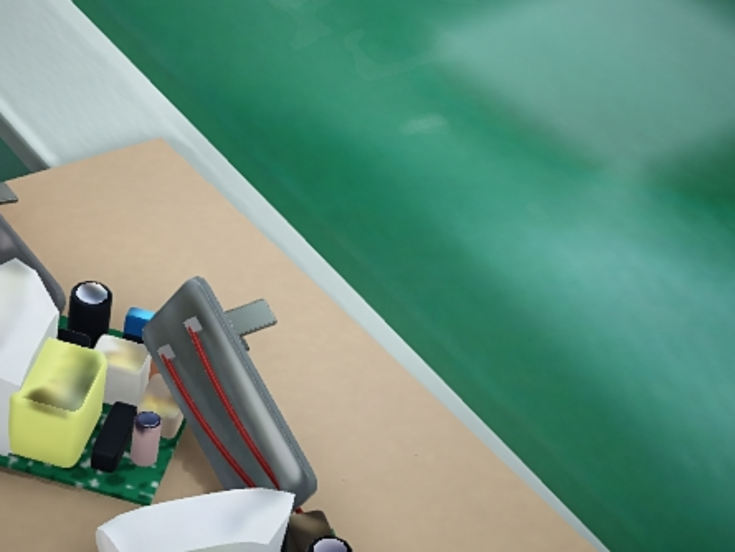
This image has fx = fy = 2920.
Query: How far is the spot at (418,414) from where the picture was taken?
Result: 25.1 inches
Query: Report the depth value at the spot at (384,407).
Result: 25.2 inches
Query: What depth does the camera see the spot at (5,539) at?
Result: 23.3 inches
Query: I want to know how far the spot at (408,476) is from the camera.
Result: 24.5 inches
